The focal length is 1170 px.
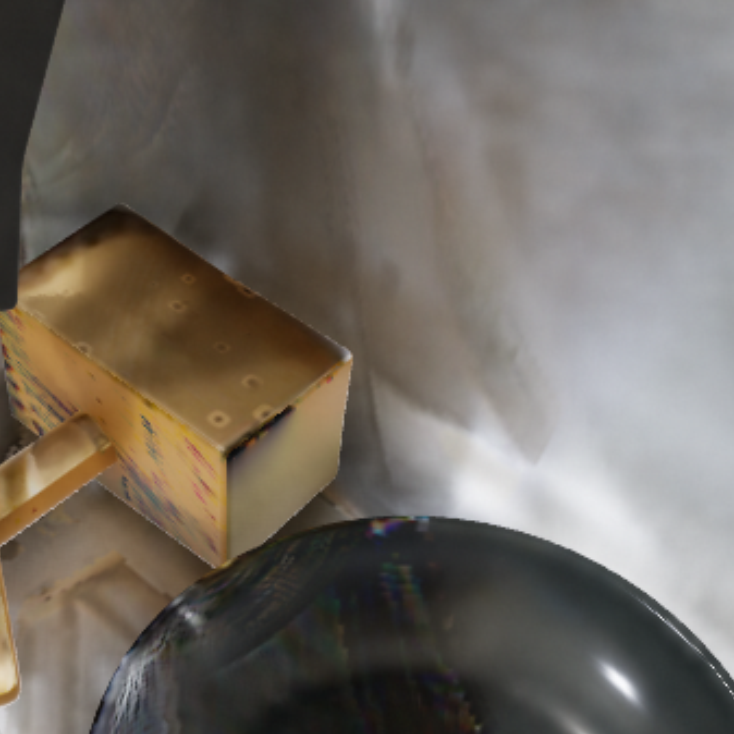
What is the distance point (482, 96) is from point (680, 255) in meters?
0.05

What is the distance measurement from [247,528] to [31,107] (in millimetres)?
105

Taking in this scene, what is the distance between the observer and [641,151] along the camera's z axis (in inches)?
8.82

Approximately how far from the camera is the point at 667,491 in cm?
25.7

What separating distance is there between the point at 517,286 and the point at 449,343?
0.089 feet

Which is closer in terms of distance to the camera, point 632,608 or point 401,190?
point 632,608

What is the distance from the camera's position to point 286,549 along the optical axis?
9.26 inches

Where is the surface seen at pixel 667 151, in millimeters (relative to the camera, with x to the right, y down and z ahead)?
(56, -40, 220)

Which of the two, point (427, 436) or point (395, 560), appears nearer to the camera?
point (395, 560)

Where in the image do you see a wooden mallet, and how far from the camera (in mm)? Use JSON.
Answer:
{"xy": [225, 375], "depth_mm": 242}

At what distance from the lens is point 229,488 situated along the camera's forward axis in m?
0.23

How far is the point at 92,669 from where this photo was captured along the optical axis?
0.24m

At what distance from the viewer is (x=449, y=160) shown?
25.6 cm

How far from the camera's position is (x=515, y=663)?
0.24 m

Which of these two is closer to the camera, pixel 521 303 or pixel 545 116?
pixel 545 116

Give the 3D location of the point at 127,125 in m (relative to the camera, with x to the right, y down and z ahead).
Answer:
(-0.067, -0.067, 0.322)

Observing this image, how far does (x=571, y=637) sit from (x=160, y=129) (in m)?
0.17

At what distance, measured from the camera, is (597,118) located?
227mm
